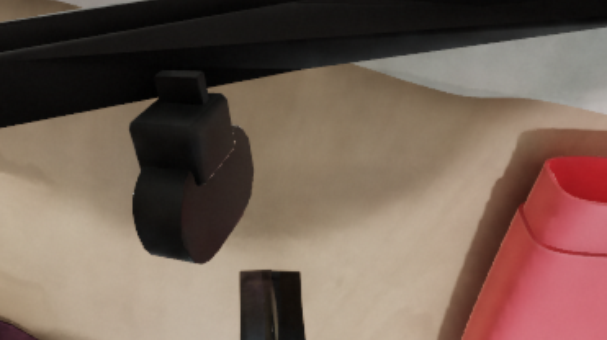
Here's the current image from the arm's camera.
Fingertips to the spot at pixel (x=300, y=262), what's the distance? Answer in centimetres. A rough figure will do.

3

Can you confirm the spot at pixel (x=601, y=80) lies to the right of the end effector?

Yes.

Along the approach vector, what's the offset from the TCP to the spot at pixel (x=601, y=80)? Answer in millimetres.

14

